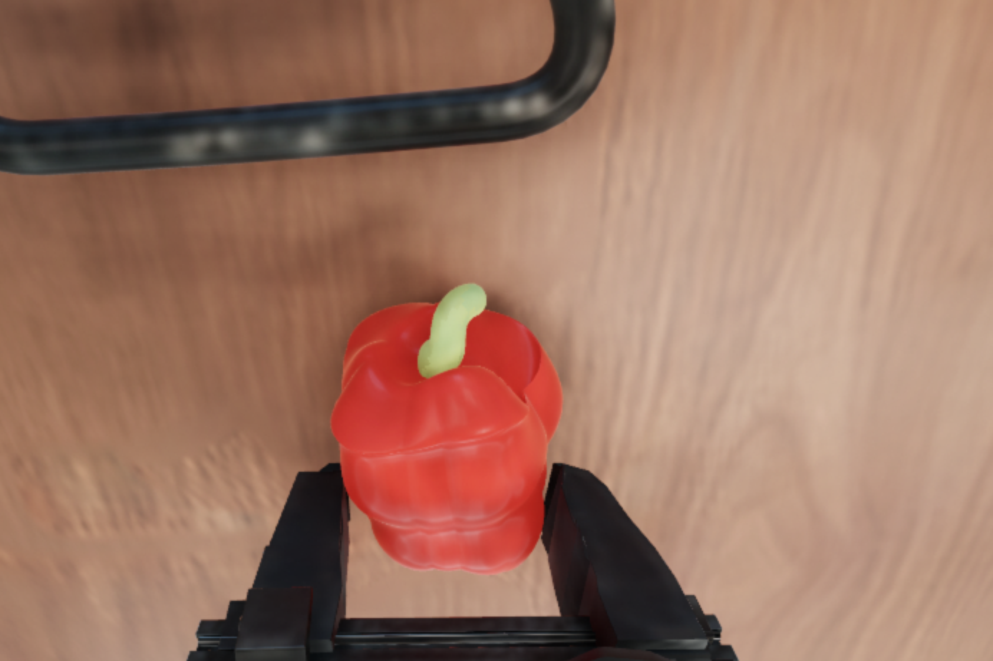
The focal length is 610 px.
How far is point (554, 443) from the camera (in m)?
0.17
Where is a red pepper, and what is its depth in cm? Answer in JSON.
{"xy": [455, 415], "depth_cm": 10.6}
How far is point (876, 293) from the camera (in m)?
0.14
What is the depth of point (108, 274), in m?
0.14
